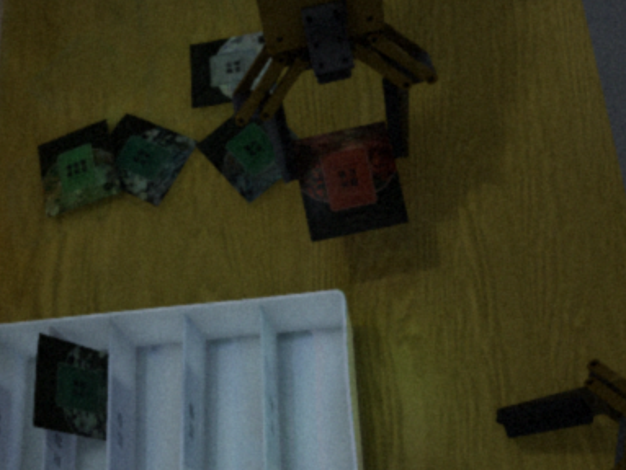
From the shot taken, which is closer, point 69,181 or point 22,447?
point 22,447

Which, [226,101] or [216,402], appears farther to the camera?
[226,101]

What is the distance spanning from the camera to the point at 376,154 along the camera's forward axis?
739 millimetres

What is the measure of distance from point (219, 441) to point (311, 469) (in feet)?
0.268

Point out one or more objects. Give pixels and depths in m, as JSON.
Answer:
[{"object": "red tea bag", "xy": [344, 198], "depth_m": 0.731}, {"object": "white tea caddy", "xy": [208, 446], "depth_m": 0.760}, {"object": "green tea bag", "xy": [89, 165], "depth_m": 0.882}]

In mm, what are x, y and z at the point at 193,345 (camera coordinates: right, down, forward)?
(-101, 93, 757)

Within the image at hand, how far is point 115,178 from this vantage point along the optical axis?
2.858 feet

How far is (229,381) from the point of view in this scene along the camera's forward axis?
78.1 cm

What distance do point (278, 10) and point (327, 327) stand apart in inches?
11.70

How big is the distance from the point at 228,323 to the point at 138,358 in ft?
0.316

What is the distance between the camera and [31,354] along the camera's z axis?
0.812 m

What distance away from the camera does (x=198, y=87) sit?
912 millimetres

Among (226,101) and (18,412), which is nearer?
(18,412)

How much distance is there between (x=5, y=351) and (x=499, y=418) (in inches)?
16.53

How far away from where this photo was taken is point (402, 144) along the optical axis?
28.29 inches

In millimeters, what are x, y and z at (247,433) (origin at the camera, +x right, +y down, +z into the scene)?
(-56, 168, 761)

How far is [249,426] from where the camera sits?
76.3cm

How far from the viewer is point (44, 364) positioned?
73.2 centimetres
